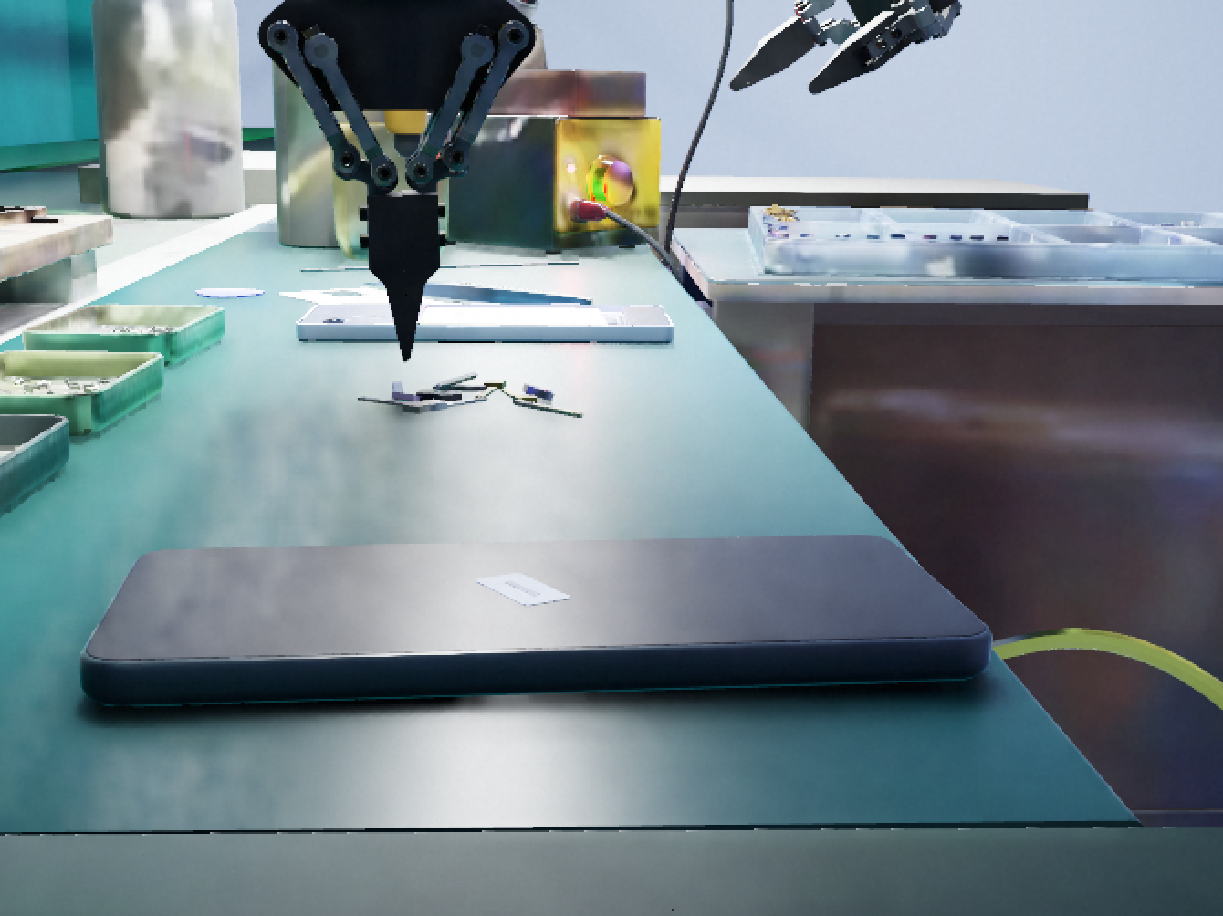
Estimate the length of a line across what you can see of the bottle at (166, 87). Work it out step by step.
True size ≈ 13.0 cm
Edge pixels: (95, 90), (238, 85)
Size in the image = √((238 - 95)² + (90 - 85)²) = 143 px
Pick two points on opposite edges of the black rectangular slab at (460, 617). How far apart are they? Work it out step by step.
True size ≈ 16.3 cm
Edge pixels: (93, 629), (961, 602)
Size in the image = √((961 - 93)² + (629 - 602)²) = 868 px
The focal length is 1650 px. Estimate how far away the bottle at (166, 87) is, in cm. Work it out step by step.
Distance = focal length × true size / size in the image = 1650 × 13.0 / 143 = 150.0 cm
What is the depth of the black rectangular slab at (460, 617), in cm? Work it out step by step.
Distance = focal length × true size / size in the image = 1650 × 16.3 / 868 = 31.0 cm
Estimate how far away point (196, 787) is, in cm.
25.4
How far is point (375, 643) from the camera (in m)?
0.292
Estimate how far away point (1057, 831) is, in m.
0.242
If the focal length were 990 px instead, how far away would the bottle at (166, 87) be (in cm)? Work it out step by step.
Distance = focal length × true size / size in the image = 990 × 13.0 / 143 = 90.0 cm
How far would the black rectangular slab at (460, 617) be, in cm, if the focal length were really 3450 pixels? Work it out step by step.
Distance = focal length × true size / size in the image = 3450 × 16.3 / 868 = 64.8 cm
